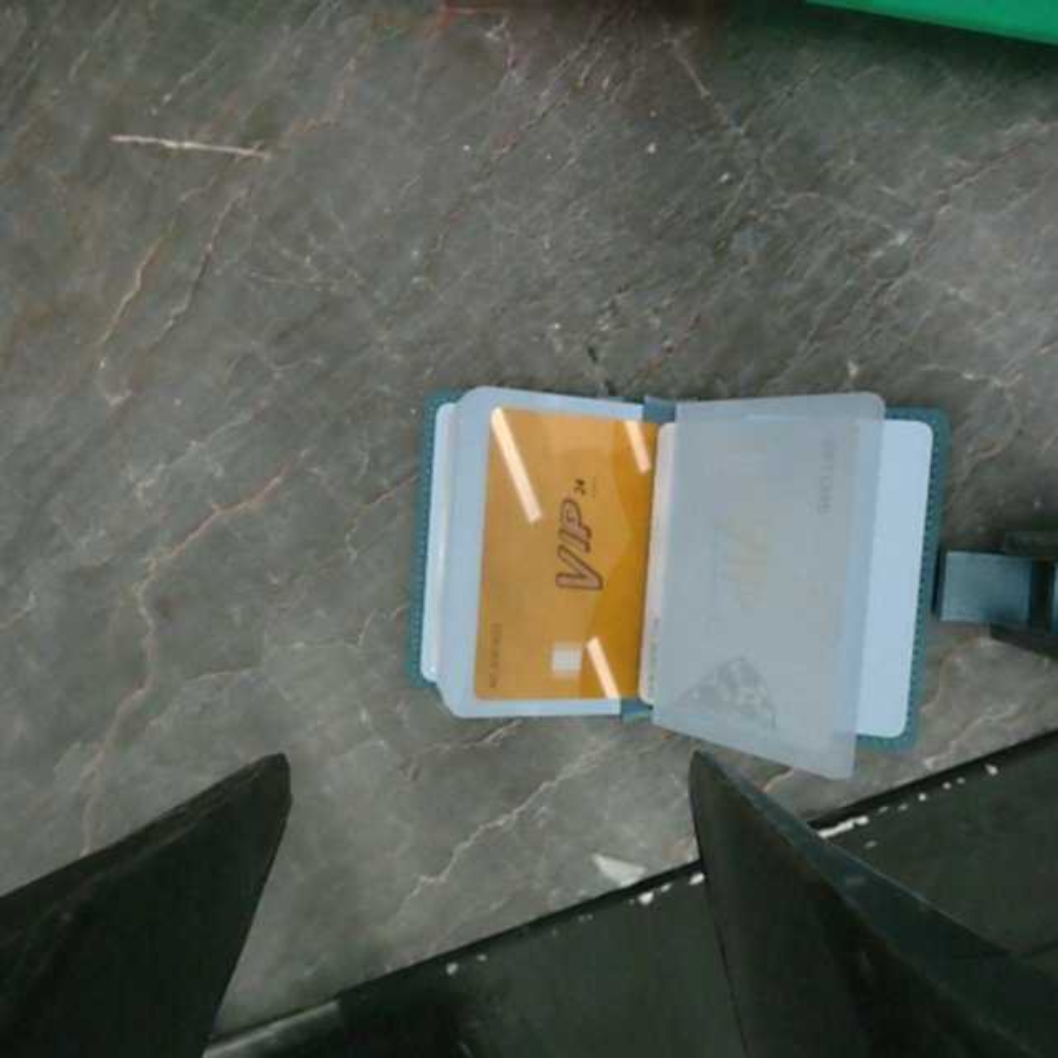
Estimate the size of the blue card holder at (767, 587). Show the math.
Physical span ~ 16.4 cm
Edge pixels: (415, 540), (932, 593)
Apparent span = sqrt((932 - 415)**2 + (593 - 540)**2) = 520 px
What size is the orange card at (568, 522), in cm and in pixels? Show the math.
Physical span ~ 8.5 cm
Edge pixels: (557, 699), (575, 415)
Apparent span = sqrt((575 - 557)**2 + (699 - 415)**2) = 285 px
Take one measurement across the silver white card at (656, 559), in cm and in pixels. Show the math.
Physical span ~ 8.5 cm
Edge pixels: (645, 702), (667, 423)
Apparent span = sqrt((667 - 645)**2 + (702 - 423)**2) = 280 px
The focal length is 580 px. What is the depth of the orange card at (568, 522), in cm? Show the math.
Depth = focal length * physical span / apparent span = 580 * 8.5 / 285 = 17.3 cm
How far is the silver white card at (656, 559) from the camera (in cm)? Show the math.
Depth = focal length * physical span / apparent span = 580 * 8.5 / 280 = 17.6 cm
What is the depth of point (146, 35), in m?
0.223
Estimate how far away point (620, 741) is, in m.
0.198
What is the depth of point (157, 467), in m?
0.227
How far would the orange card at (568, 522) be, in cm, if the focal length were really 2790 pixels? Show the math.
Depth = focal length * physical span / apparent span = 2790 * 8.5 / 285 = 83.2 cm
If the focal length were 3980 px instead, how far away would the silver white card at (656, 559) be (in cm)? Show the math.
Depth = focal length * physical span / apparent span = 3980 * 8.5 / 280 = 120.8 cm
